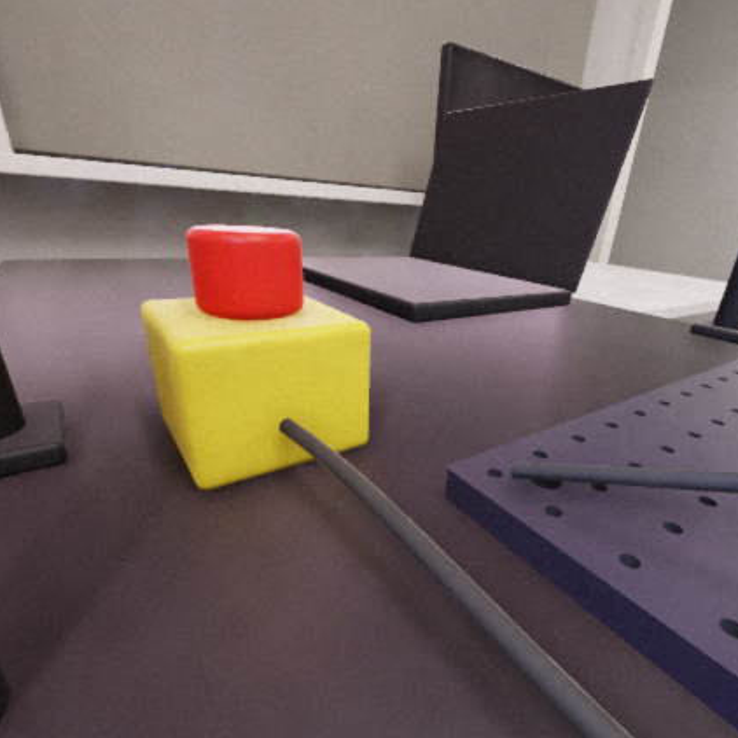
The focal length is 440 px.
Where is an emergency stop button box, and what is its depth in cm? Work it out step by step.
Pixel: (259, 315)
Edge pixels: (224, 225), (292, 464)
Apparent size = √((292 - 224)² + (464 - 225)²) = 248 px
Physical size ≈ 8.7 cm
Depth = focal length × physical size / apparent size = 440 × 8.7 / 248 = 15.4 cm
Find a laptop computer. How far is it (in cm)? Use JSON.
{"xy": [562, 165], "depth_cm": 54.1}
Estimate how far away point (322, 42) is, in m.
1.001
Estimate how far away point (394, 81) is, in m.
1.128
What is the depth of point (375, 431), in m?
0.205
